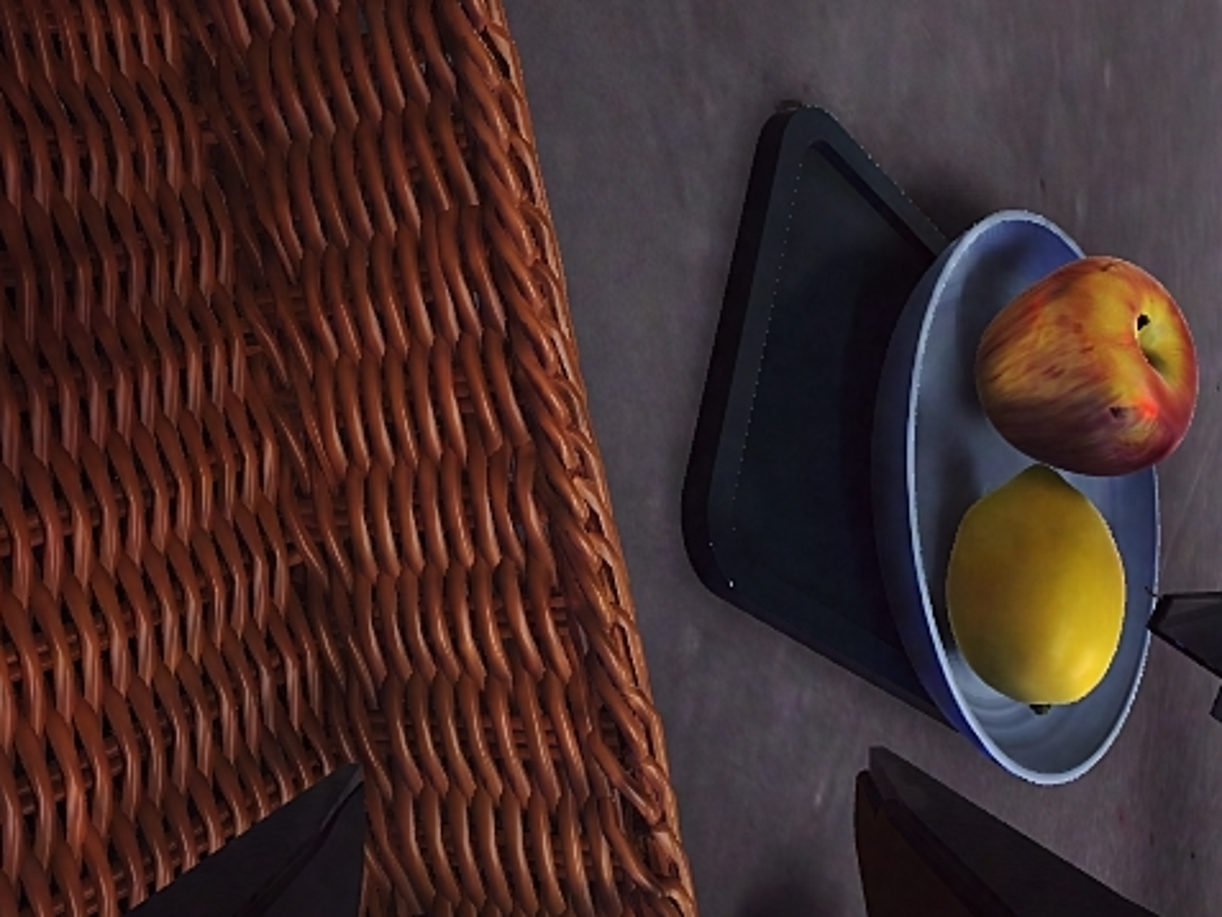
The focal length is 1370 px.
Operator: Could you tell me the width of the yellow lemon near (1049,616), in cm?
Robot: Probably around 6.0 cm.
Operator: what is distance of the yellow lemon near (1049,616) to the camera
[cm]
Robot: About 42.6 cm from the camera.
